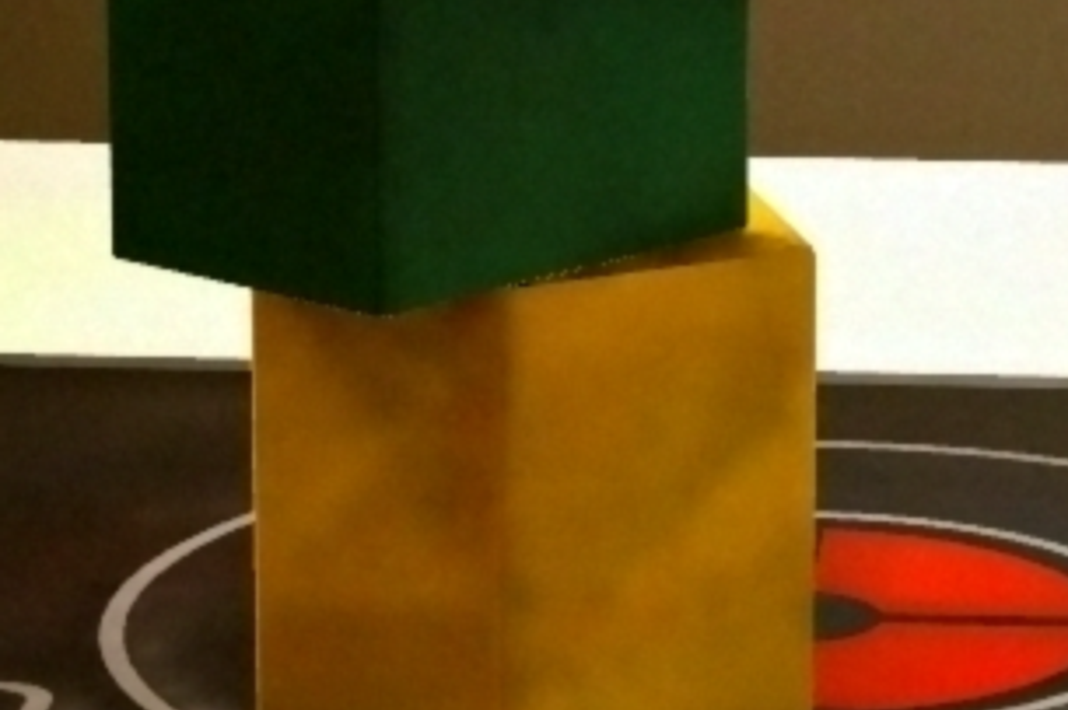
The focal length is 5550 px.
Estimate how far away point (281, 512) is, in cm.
39.2
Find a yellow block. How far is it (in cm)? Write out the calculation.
Pixel: (453, 491)
Endpoints: (256, 519), (815, 509)
Size in pixels = sqrt((815 - 256)**2 + (519 - 509)**2) = 559 px
Physical size ~ 4.0 cm
Depth = focal length * physical size / size in pixels = 5550 * 4.0 / 559 = 39.7 cm
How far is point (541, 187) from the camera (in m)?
0.374
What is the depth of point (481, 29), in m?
0.367
